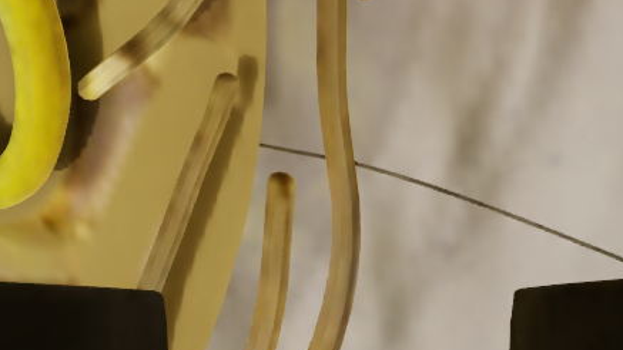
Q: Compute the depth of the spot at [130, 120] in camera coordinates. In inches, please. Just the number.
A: 6.2
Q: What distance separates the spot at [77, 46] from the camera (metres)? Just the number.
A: 0.161
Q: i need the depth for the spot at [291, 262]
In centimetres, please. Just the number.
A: 20.5
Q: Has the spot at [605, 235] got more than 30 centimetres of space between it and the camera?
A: No
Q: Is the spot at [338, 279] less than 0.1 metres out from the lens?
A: No
